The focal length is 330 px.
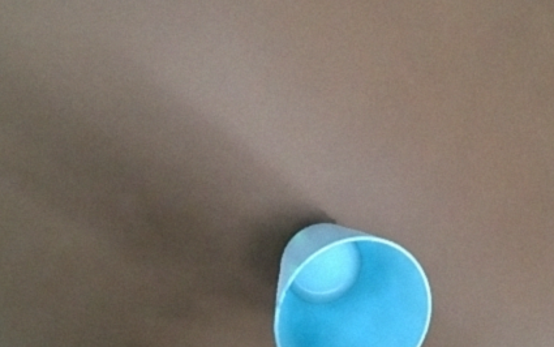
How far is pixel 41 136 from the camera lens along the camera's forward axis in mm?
218

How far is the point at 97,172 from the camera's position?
220 mm

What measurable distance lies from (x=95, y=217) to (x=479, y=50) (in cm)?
28.4

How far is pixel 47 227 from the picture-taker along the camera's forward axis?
8.69 inches

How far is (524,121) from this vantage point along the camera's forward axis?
23.6 centimetres

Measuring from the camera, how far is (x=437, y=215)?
0.235 metres

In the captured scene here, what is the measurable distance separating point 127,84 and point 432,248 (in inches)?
9.13

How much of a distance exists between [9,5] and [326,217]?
20.8 cm

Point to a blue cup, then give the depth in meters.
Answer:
(357,296), 0.212 meters

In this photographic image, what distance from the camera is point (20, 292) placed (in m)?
0.222

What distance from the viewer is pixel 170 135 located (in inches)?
8.69

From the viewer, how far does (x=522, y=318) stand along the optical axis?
245 mm

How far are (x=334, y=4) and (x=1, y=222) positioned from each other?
9.18 inches

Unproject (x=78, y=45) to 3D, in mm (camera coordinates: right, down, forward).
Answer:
(-103, -70, 216)

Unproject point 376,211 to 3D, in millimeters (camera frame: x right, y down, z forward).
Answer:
(76, 29, 232)
